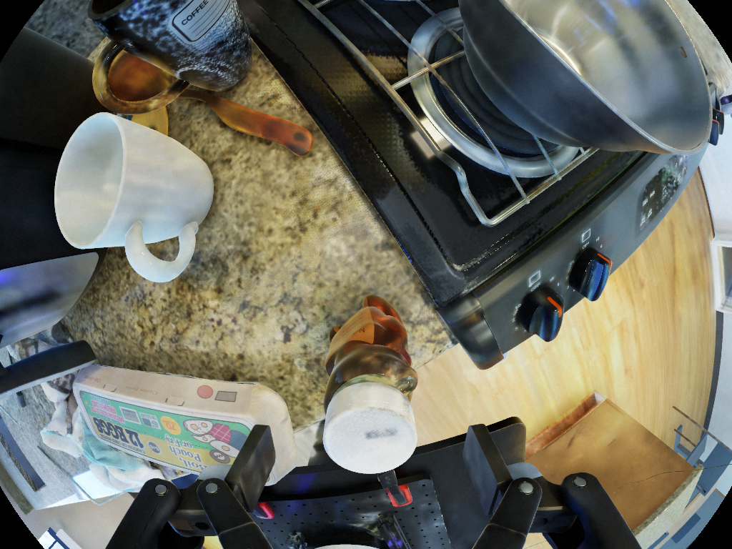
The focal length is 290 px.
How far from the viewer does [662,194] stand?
0.247m

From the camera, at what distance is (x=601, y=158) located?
8.54 inches

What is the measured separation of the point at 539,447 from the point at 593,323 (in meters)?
0.711

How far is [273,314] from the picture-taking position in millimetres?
252

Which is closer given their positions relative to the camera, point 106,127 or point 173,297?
point 106,127

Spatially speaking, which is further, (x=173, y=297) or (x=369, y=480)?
(x=369, y=480)

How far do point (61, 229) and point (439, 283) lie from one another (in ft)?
0.952

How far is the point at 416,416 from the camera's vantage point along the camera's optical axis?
122.8 cm

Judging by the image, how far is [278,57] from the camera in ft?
0.660

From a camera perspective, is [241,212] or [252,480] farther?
[241,212]

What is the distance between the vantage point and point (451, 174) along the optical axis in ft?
0.726

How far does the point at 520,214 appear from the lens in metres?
0.226

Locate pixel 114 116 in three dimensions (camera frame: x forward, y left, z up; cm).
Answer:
(10.9, 15.0, 9.4)

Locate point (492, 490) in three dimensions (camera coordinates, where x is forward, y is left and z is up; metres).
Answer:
(0.075, -0.044, -0.075)

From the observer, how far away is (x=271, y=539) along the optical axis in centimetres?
34.8

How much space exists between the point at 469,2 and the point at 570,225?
204mm

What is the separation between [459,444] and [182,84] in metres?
0.495
